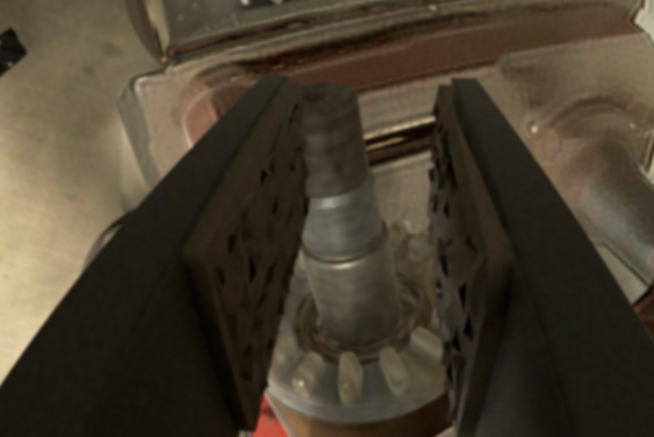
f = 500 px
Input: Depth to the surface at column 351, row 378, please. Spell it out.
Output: one hundred sixty-four millimetres
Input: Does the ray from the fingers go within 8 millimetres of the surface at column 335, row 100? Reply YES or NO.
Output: NO
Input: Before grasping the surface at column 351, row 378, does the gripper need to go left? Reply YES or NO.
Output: YES
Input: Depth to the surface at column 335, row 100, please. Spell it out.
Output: one hundred forty-seven millimetres
